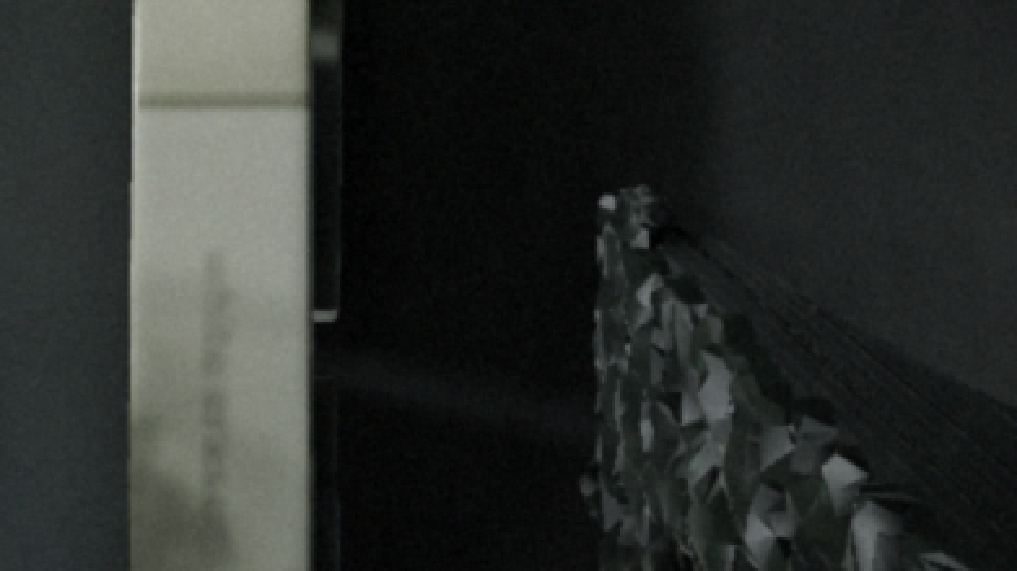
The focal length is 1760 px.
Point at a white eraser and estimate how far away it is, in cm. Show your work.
Location: (242, 346)
Opposite edges: (130, 347), (313, 347)
Span in pixels = 313 - 130 = 183 px
Physical span ≈ 1.1 cm
Distance from the camera = focal length * physical span / span in pixels = 1760 * 1.1 / 183 = 10.6 cm
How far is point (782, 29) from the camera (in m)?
0.140
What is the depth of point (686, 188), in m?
0.138
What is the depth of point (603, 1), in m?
0.141
